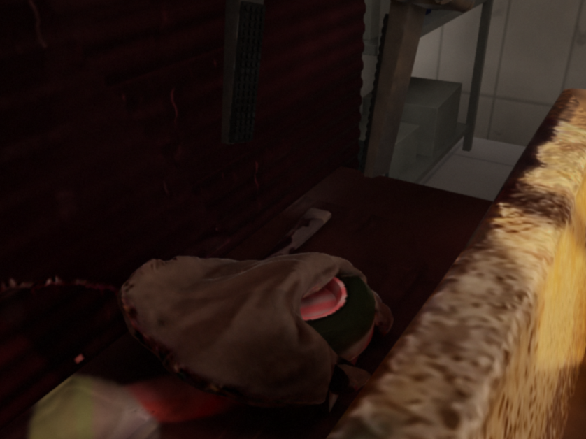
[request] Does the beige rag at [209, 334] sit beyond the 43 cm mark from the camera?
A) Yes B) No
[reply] B) No
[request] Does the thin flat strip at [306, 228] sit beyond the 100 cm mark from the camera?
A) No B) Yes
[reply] A) No
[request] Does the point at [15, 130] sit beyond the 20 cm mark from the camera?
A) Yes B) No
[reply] A) Yes
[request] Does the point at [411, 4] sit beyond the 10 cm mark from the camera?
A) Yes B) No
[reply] A) Yes
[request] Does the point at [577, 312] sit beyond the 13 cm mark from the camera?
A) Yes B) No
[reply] A) Yes
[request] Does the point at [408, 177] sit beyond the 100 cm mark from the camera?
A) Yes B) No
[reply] A) Yes
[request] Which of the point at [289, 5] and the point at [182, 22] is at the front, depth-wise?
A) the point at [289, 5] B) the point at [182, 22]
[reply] B) the point at [182, 22]
